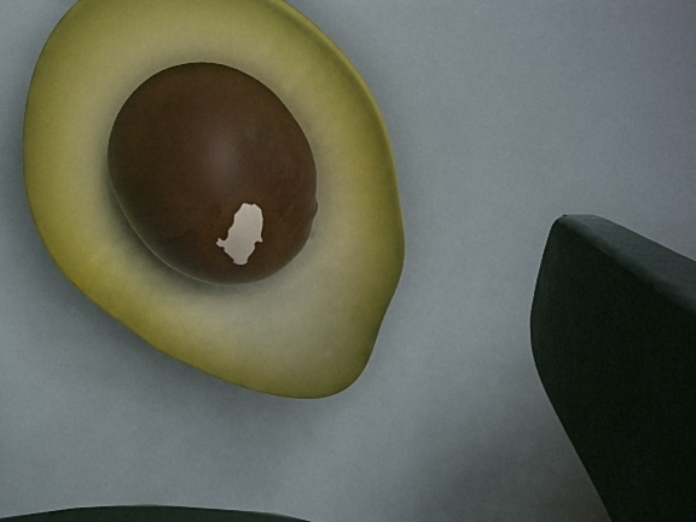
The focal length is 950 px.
* **the spot at x=503, y=239 lateral position vs fingertips:** 6 cm to the right.
* **the spot at x=59, y=64 ahead of fingertips along the gripper's axis:** 3 cm.
* **the spot at x=59, y=64 side relative to gripper (left/right):** Left.
* **end effector to the spot at x=503, y=239 axial:** 7 cm.
* **TCP vertical move in camera frame for the spot at x=59, y=64:** Up.
